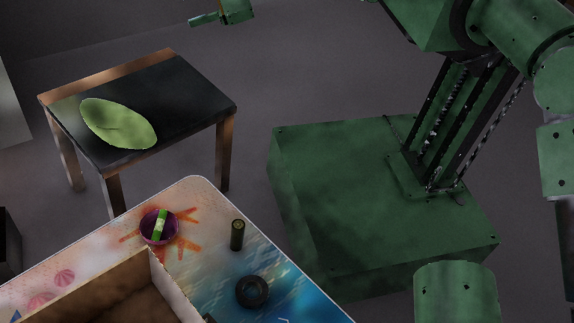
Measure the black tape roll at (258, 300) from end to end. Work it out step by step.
Real size ~ 6.1 cm
Edges: (251, 274), (251, 309)
Size in the image = 309 - 274 = 35 px
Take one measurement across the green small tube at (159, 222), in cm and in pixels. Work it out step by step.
Real size ~ 6.3 cm
Edges: (154, 240), (164, 209)
Size in the image = sqrt((164 - 154)**2 + (240 - 209)**2) = 33 px
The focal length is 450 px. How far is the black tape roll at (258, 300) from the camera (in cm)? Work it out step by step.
Depth = focal length * real size / size in the image = 450 * 6.1 / 35 = 78.4 cm
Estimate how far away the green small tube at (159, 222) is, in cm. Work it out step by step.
Depth = focal length * real size / size in the image = 450 * 6.3 / 33 = 85.9 cm
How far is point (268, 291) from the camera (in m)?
0.79
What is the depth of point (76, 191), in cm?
140.9
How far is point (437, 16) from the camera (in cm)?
71.0
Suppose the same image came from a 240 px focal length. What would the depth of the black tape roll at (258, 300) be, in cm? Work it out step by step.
Depth = focal length * real size / size in the image = 240 * 6.1 / 35 = 41.8 cm
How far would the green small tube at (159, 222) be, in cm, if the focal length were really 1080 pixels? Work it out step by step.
Depth = focal length * real size / size in the image = 1080 * 6.3 / 33 = 206.2 cm
